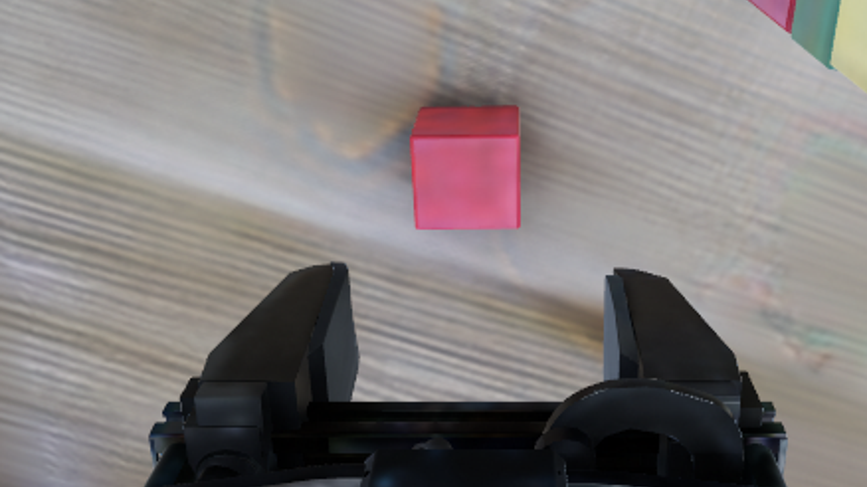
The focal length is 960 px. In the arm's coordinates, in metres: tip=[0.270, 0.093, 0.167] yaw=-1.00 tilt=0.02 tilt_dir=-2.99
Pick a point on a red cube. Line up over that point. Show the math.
Red cube: pixel (480, 175)
Going straight down, the gripper lands at: (489, 180)
Error right in the picture ≈ -0.003 m
Error up in the picture ≈ 0.002 m
Picture right, in the arm's axes = (cos(yaw), sin(yaw)) = (cos(-1.00), sin(-1.00)) = (0.540, -0.841)
Picture up, in the arm's axes = (-sin(yaw), cos(yaw)) = (0.841, 0.540)
Move = error right × picture right + error up × picture up = -0.003 × (0.540, -0.841) + 0.002 × (0.841, 0.540) = (0.000, 0.004) m
Target = tip + move = (0.270, 0.093) + (0.000, 0.004) = (0.270, 0.097) m
Length of the move = √(0.000² + 0.004²) = 0.004 m
Lined up already (within 0.02 m)? 0.004 < 0.02, so yes
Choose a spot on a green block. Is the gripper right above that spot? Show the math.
Green block: pixel (822, 14)
Going straight down, the gripper lands at: (489, 180)
Error right in the picture ≈ 0.070 m
Error up in the picture ≈ 0.056 m
Picture right, in the arm's axes = (cos(yaw), sin(yaw)) = (cos(-1.00), sin(-1.00)) = (0.540, -0.841)
Picture up, in the arm's axes = (-sin(yaw), cos(yaw)) = (0.841, 0.540)
Move = error right × picture right + error up × picture up = 0.070 × (0.540, -0.841) + 0.056 × (0.841, 0.540) = (0.085, -0.029) m
Target = tip + move = (0.270, 0.093) + (0.085, -0.029) = (0.355, 0.064) m
Length of the move = √(0.085² + (-0.029)²) = 0.090 m
Lined up (within 0.02 m)? 0.090 ≥ 0.02, so no
